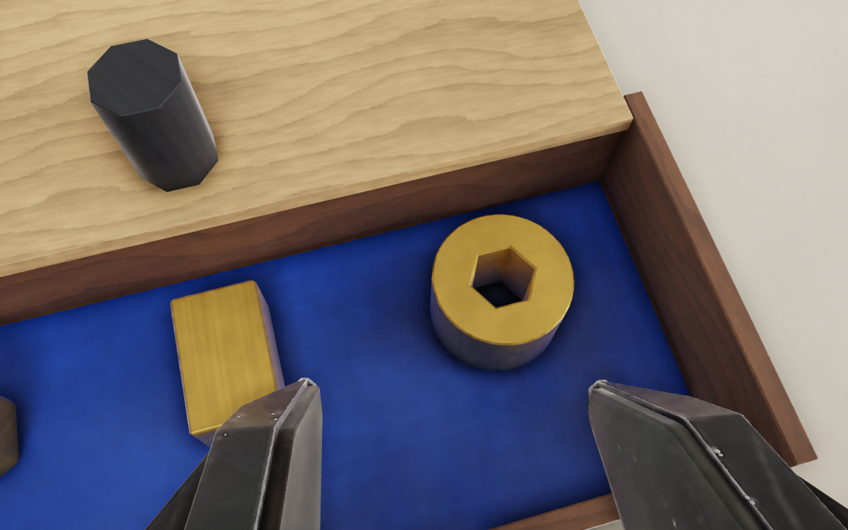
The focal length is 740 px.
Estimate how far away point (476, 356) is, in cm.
13.8
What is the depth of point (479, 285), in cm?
15.1
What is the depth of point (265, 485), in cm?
6.8
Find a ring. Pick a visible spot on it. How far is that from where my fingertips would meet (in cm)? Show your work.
Where the fingertips would meet: at (449, 409), depth ≈ 10.9 cm
Ring: at (490, 329), depth ≈ 13.0 cm
Ahead = object depth - fingertip depth = 13.0 - 10.9 = 2.1 cm
Right of the fingertips ≈ 0.8 cm
Down from the fingertips ≈ -1.0 cm
Straight-line distance = sqrt(ahead^2 + right^2 + down^2) = sqrt(2.1^2 + 0.8^2 + (-1.0)^2) = 2.5 cm
